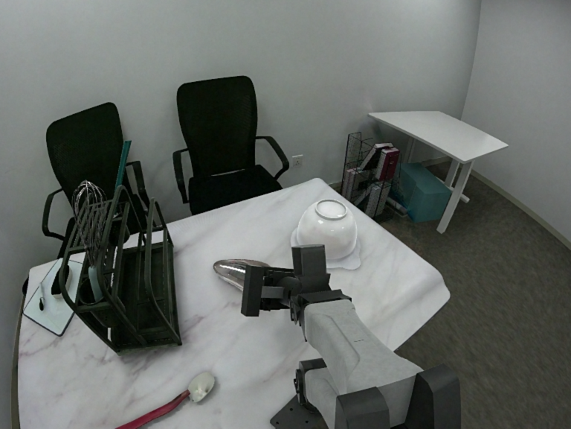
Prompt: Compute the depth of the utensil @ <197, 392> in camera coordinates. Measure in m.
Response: 0.425

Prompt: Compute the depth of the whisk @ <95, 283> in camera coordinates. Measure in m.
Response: 0.385

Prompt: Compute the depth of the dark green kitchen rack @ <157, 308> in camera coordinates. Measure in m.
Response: 0.413

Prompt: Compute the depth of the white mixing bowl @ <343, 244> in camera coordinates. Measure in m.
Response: 0.695

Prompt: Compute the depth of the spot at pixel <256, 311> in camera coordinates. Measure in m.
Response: 0.433

